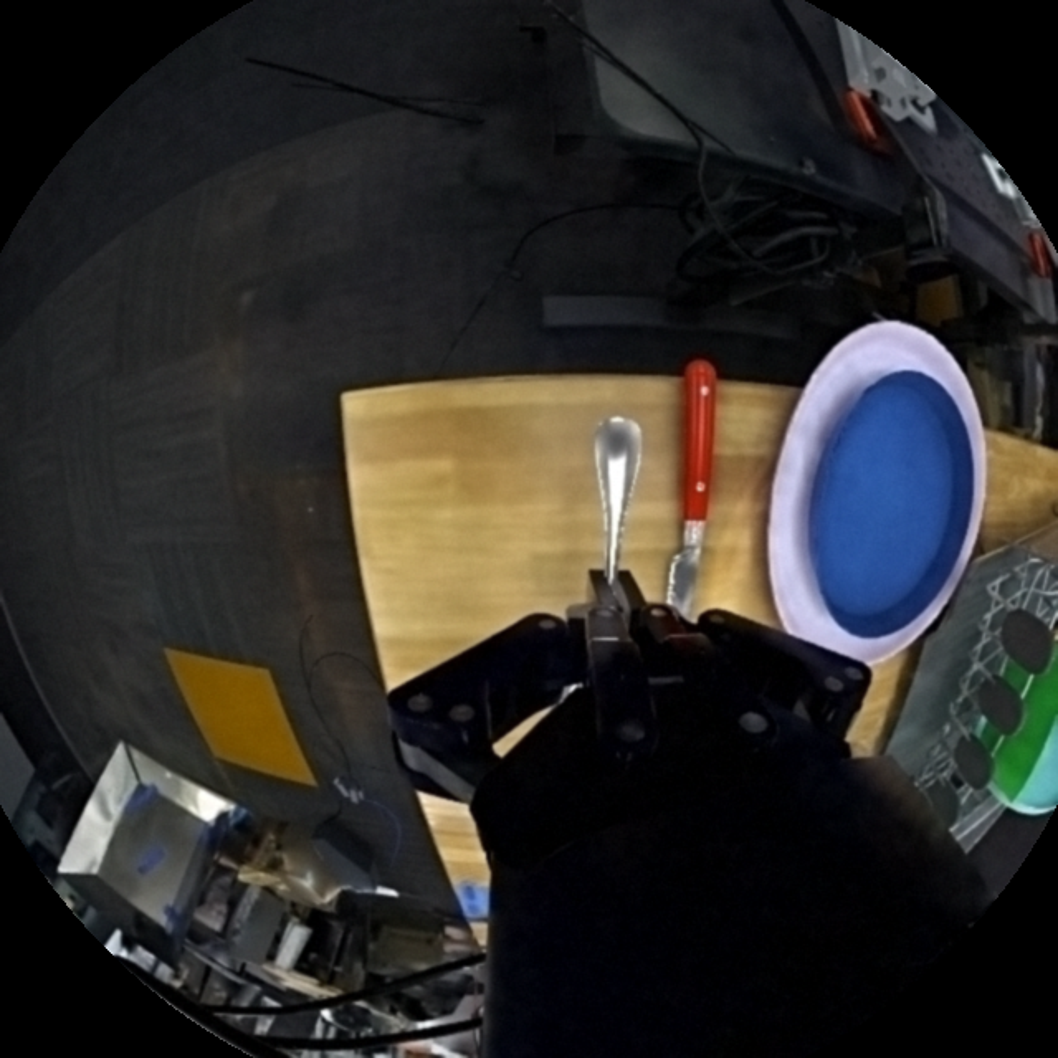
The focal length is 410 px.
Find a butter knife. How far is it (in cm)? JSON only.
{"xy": [701, 447], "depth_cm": 19.6}
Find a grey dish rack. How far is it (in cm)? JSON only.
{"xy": [934, 695], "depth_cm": 23.7}
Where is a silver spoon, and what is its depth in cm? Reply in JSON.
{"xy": [614, 462], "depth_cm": 15.1}
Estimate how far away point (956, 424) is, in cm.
17.6
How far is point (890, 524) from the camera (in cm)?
21.1
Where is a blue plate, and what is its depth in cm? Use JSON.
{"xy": [885, 508], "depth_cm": 20.8}
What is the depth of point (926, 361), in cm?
17.5
